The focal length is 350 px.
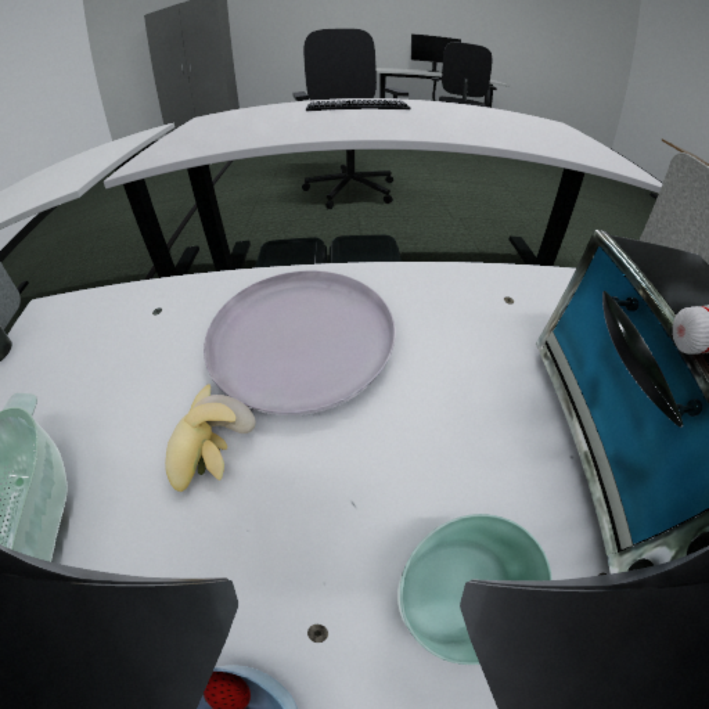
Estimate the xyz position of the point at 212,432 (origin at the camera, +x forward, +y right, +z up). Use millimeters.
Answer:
(391, -171, -94)

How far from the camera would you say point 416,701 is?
0.662 feet

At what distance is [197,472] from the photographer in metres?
0.359

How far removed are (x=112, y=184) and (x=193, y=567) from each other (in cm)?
90.9

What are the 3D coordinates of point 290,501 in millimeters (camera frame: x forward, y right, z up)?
(341, -67, -155)

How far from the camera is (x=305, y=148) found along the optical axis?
0.700 metres

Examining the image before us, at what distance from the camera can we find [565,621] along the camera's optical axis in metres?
0.036

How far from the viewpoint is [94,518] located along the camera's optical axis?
30.8 centimetres

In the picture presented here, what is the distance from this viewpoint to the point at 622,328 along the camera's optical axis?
0.228 meters

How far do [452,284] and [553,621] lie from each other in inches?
22.50

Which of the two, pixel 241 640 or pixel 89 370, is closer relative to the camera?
pixel 241 640

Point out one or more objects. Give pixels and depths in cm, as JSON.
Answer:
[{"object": "keyboard", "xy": [324, 105], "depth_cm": 99.4}, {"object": "light purple round plate", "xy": [280, 327], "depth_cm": 50.2}]

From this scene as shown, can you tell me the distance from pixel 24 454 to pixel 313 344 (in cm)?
46.9

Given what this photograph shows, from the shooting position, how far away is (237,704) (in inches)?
6.82

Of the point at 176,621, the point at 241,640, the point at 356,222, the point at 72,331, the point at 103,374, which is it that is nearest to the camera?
the point at 176,621

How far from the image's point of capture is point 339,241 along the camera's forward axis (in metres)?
1.453

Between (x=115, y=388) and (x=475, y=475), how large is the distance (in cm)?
50.2

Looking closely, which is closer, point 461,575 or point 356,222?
point 461,575
